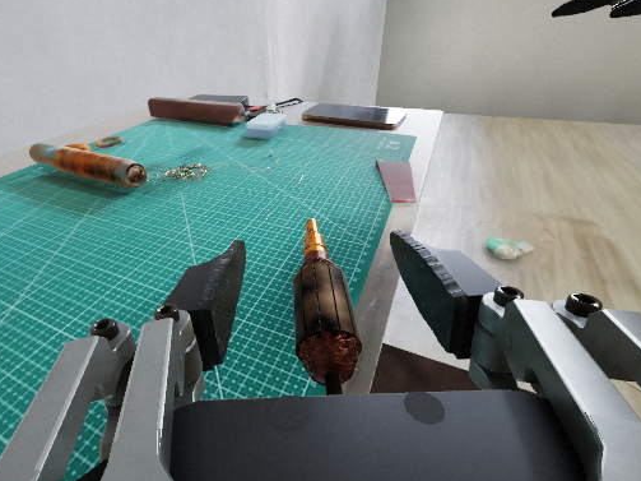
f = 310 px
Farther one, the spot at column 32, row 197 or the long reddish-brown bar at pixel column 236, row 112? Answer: The long reddish-brown bar at pixel column 236, row 112
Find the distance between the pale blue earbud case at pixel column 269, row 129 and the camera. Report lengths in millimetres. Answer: 434mm
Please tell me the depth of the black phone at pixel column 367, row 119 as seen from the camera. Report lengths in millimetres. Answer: 479mm
